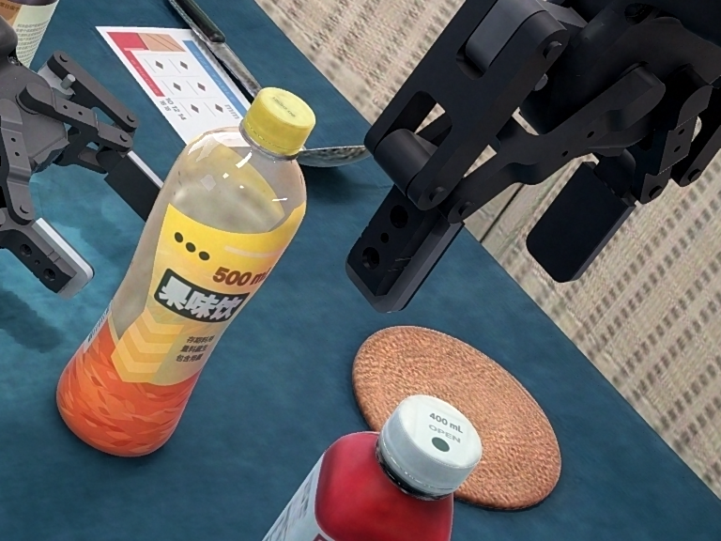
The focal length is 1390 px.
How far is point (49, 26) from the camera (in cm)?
103.6
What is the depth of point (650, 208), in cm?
121.0
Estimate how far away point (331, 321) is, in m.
0.931
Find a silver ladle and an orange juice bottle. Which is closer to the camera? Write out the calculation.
Silver ladle: at (238, 71), depth ≈ 110.3 cm
Orange juice bottle: at (115, 379), depth ≈ 71.1 cm
Depths: 71.1 < 110.3
Answer: orange juice bottle
